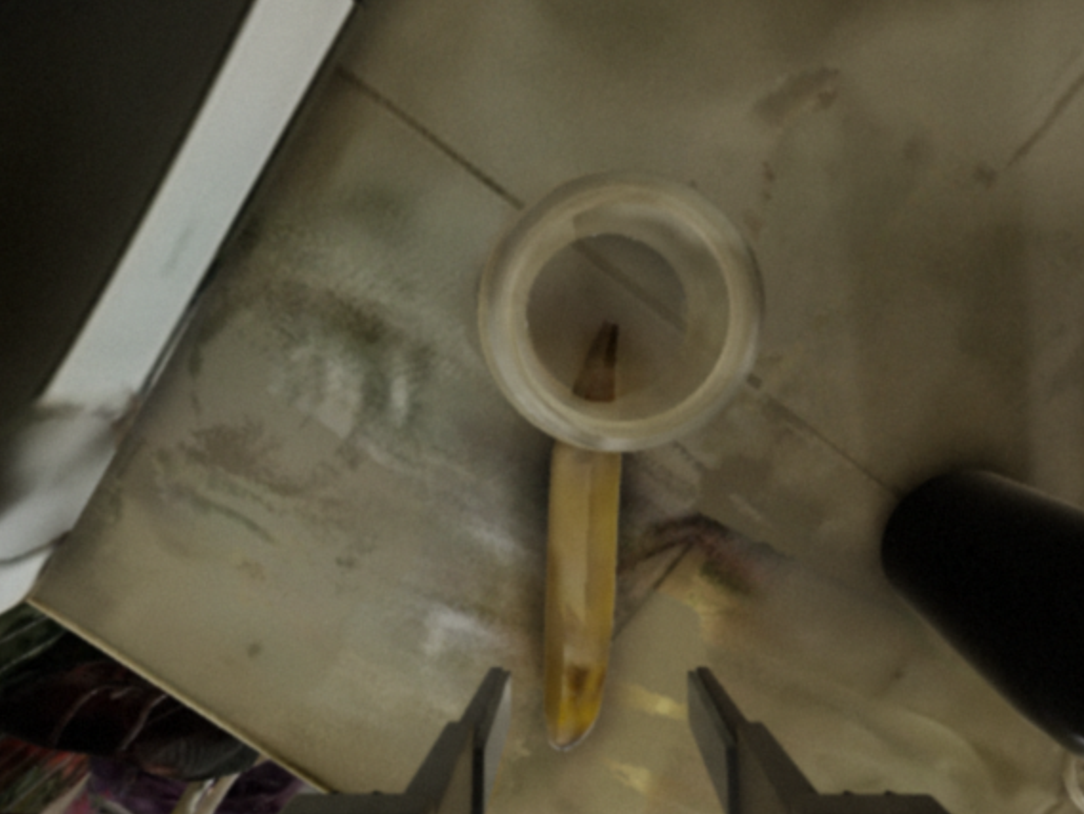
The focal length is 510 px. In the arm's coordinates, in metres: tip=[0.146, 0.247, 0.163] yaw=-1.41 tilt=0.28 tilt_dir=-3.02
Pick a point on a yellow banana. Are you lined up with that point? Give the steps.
Yellow banana: at (570, 662)
Where the gripper would land: (596, 595)
Offset right in the image ≈ -0.013 m
Offset up in the image ≈ -0.033 m
Image right, in the arm's axes = (cos(yaw), sin(yaw)) = (cos(-1.41), sin(-1.41)) = (0.160, -0.987)
Image up, in the arm's axes = (-sin(yaw), cos(yaw)) = (0.987, 0.160)
Move = offset right · image right + offset up · image up = -0.013 · (0.160, -0.987) + (-0.033) · (0.987, 0.160) = (-0.035, 0.008) m
Goal = tip + move = (0.146, 0.247) + (-0.035, 0.008) = (0.111, 0.255) m
Length of the move = √((-0.035)² + 0.008²) = 0.036 m
Lined up (within 0.02 m)? 0.036 ≥ 0.02, so no
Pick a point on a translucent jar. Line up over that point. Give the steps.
Translucent jar: at (595, 233)
Where the gripper would land: (596, 595)
Offset right in the image ≈ -0.001 m
Offset up in the image ≈ 0.168 m
Image right, in the arm's axes = (cos(yaw), sin(yaw)) = (cos(-1.41), sin(-1.41)) = (0.160, -0.987)
Image up, in the arm's axes = (-sin(yaw), cos(yaw)) = (0.987, 0.160)
Move = offset right · image right + offset up · image up = -0.001 · (0.160, -0.987) + 0.168 · (0.987, 0.160) = (0.166, 0.028) m
Goal = tip + move = (0.146, 0.247) + (0.166, 0.028) = (0.312, 0.275) m
Length of the move = √(0.166² + 0.028²) = 0.168 m
Lined up already (within 0.02 m)? 0.168 ≥ 0.02, so no
